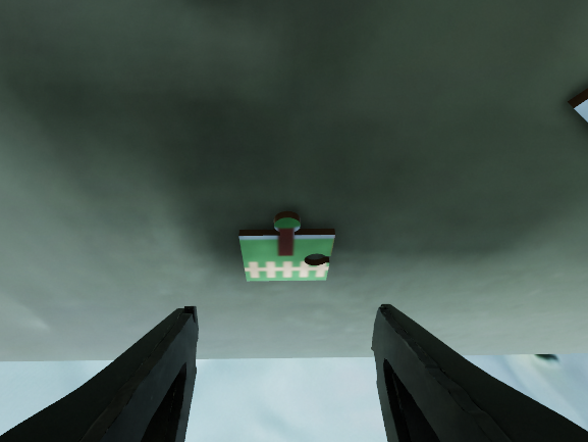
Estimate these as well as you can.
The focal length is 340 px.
Need depth of the point at (x=423, y=409) from the camera.
Roughly 0.066 m from the viewpoint.

Need depth of the point at (x=560, y=418) from the camera.
It's 0.051 m away.

How far is the point at (x=314, y=250) from me, looking through this camera?
Its depth is about 0.114 m.

